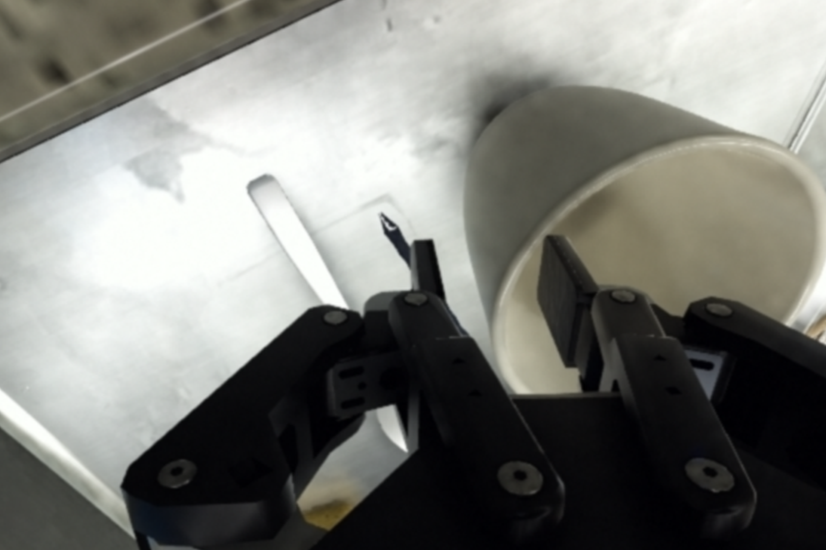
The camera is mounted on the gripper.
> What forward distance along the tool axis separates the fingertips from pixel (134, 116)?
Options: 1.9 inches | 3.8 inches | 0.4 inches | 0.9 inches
1.9 inches
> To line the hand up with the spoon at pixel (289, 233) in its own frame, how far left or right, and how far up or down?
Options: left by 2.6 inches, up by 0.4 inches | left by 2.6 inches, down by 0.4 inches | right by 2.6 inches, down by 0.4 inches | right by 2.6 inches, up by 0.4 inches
left by 2.6 inches, down by 0.4 inches
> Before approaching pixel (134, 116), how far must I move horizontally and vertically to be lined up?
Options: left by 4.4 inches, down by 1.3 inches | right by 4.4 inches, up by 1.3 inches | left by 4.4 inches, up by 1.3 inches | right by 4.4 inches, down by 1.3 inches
left by 4.4 inches, up by 1.3 inches
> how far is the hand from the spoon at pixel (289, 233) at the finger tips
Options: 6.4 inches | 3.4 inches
3.4 inches
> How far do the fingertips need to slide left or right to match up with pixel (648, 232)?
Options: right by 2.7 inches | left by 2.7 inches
right by 2.7 inches
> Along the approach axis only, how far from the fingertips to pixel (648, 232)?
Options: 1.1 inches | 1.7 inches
1.7 inches
